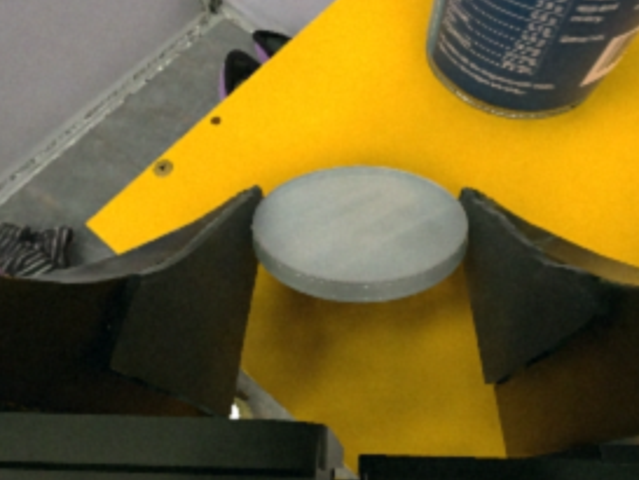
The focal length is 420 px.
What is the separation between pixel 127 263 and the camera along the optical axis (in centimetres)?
8.8

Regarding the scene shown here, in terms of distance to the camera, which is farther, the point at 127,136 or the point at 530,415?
the point at 127,136

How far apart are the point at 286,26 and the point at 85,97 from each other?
34.1 cm

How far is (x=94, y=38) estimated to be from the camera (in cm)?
64.2

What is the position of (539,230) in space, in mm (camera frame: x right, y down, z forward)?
(54, -3, 99)

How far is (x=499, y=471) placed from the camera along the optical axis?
71 mm

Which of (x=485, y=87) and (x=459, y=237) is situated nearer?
(x=459, y=237)

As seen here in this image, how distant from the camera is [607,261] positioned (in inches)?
3.10

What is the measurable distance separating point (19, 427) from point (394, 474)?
59 millimetres

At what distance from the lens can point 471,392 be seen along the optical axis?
0.470 ft

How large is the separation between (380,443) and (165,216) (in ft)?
0.390

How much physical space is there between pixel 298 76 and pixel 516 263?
14.4 centimetres

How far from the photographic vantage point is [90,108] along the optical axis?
68.9cm

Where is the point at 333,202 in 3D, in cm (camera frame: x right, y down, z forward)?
(0.6, -1.3, 14.3)

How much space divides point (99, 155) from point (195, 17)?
0.315m

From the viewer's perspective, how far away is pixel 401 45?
0.199 metres

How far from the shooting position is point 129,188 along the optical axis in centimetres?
18.4

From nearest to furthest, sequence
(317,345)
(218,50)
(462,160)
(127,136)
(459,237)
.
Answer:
(459,237), (317,345), (462,160), (127,136), (218,50)

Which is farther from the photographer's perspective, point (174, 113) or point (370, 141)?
point (174, 113)

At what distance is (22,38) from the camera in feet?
1.877

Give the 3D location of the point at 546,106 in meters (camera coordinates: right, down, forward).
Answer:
(0.096, -0.057, 0.168)

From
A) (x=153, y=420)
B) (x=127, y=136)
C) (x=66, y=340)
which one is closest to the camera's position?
(x=153, y=420)

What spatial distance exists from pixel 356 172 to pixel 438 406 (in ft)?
0.289
